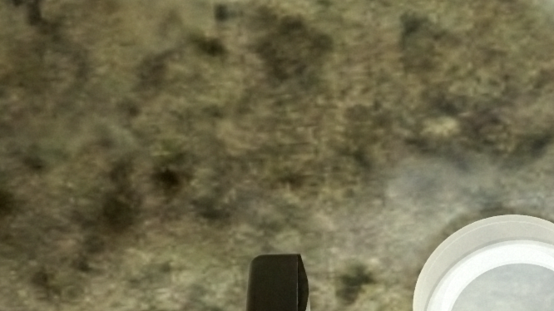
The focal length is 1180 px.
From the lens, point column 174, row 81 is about 7 inches away.
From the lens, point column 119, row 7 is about 7 inches away.
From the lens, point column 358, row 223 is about 8 inches away.
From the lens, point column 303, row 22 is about 7 inches away.
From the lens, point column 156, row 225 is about 8 inches away.
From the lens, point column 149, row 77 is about 7 inches away.
